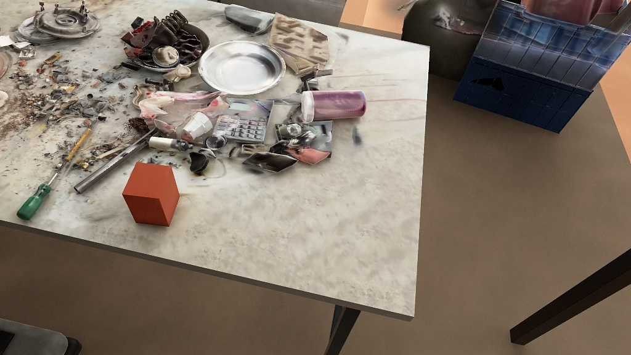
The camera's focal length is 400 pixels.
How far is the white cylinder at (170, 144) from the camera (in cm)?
93.9
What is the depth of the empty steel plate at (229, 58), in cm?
111.8
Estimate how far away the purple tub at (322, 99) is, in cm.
107.7
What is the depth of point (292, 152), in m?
0.994
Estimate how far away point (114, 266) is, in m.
1.569
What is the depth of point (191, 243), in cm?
82.8
